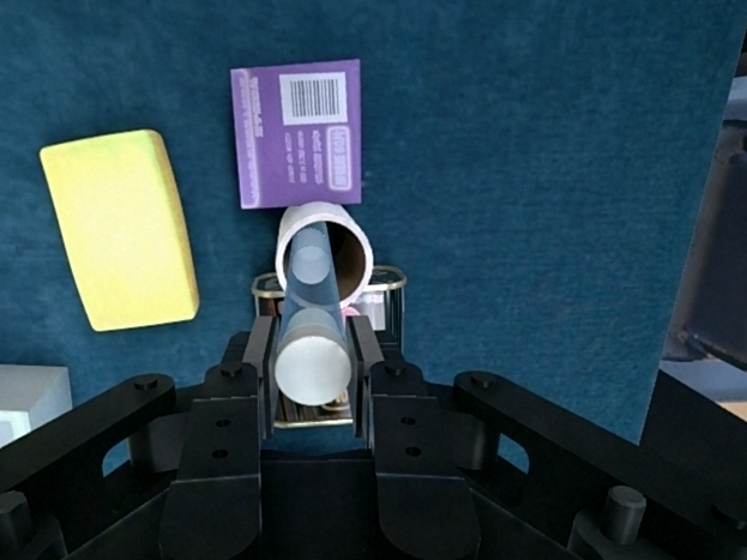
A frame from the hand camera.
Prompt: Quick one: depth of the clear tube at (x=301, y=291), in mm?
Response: That's 168 millimeters.

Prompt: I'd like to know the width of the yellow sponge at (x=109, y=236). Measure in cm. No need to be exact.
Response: roughly 7 centimeters

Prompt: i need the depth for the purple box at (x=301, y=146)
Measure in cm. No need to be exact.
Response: 27 centimeters or so.

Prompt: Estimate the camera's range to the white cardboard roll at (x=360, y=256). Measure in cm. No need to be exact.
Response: Estimated at 26 centimeters.

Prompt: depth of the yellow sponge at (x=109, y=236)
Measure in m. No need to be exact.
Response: 0.29 meters from the camera.

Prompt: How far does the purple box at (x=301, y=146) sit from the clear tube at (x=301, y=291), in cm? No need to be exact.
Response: Close to 13 centimeters.

